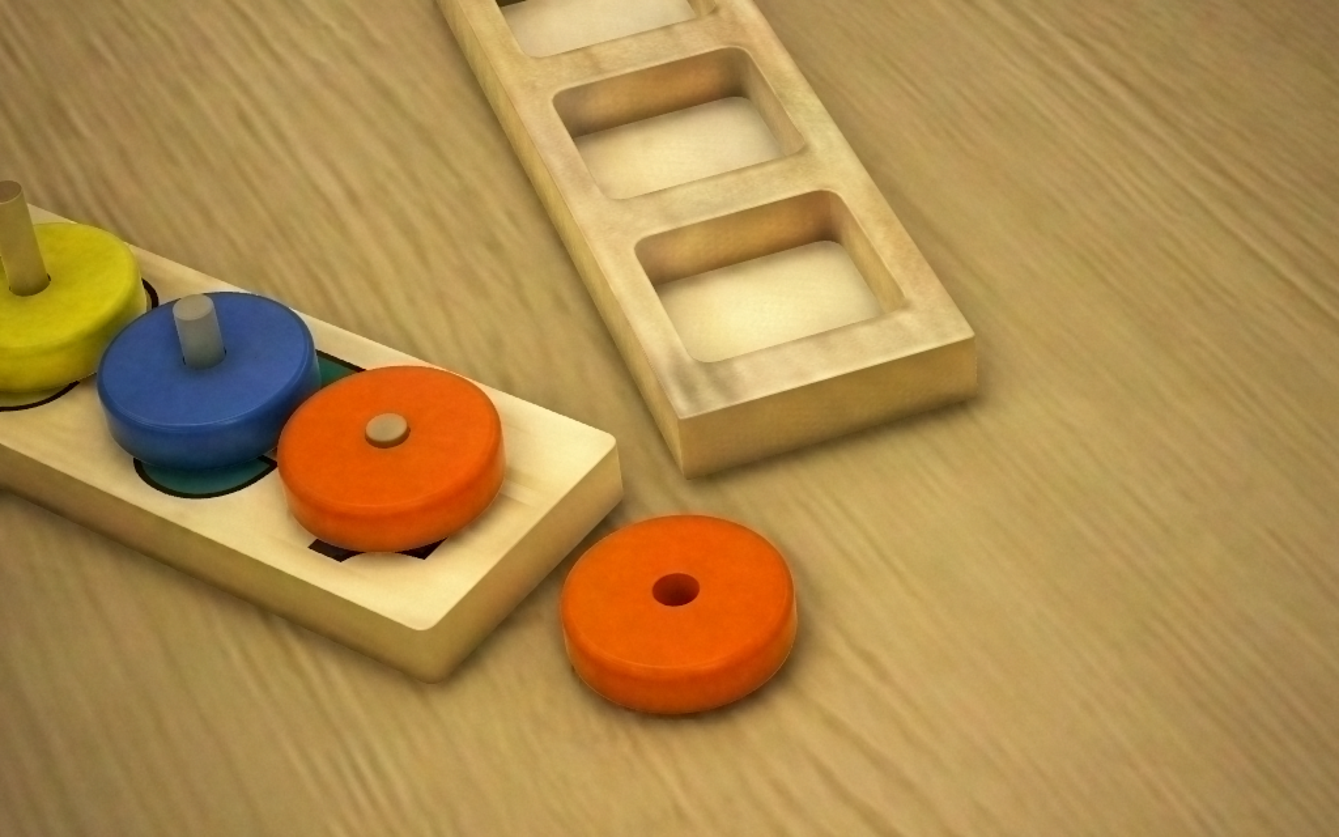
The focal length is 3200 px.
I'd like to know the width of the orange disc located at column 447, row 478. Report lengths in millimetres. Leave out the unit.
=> 37
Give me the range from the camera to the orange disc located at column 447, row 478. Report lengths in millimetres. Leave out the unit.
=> 516
